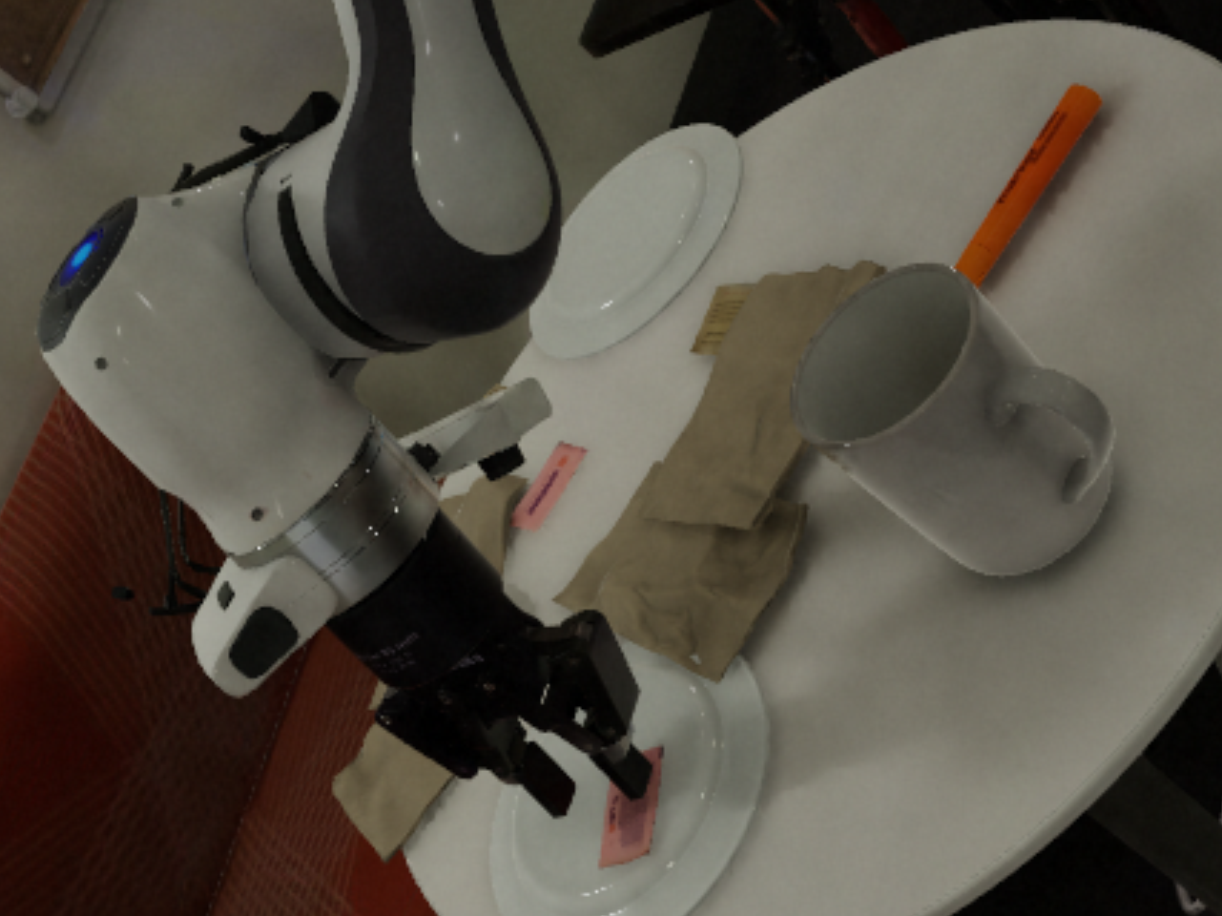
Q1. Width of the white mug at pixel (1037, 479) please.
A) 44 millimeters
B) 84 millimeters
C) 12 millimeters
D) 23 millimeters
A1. B

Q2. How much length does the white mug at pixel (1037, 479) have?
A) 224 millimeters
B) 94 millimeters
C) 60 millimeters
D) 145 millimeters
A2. D

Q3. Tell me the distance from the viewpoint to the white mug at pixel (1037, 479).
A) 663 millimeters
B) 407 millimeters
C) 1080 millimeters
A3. A

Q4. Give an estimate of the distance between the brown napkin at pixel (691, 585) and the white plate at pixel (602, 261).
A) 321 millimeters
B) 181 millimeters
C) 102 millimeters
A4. A

